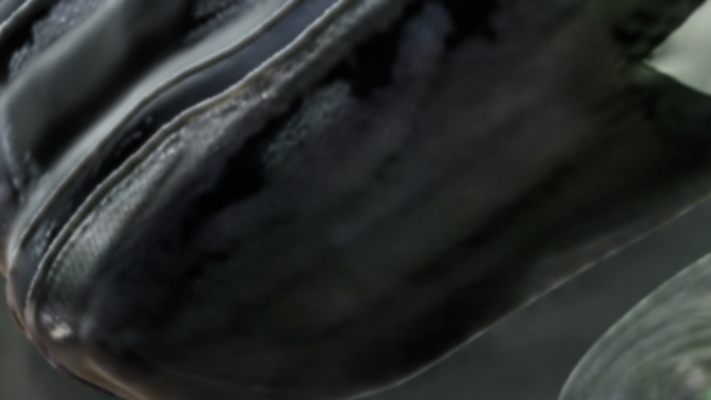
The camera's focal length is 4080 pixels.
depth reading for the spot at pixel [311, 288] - 219 centimeters
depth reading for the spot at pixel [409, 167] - 215 centimeters
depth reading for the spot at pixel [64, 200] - 222 centimeters
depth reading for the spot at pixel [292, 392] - 227 centimeters
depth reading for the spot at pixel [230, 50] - 218 centimeters
